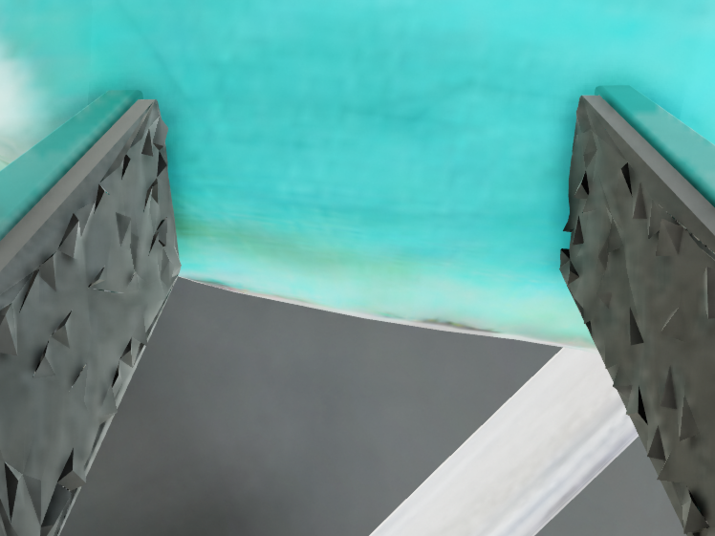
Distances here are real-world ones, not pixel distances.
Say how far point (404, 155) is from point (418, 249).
1.2 centimeters

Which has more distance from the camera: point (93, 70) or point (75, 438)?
point (93, 70)

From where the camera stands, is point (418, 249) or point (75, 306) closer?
point (75, 306)

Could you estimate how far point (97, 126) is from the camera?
7.5 centimeters

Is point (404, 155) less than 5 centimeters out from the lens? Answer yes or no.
no

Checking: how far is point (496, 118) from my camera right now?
9.1 centimeters

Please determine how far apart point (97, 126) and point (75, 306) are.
2.2 centimeters

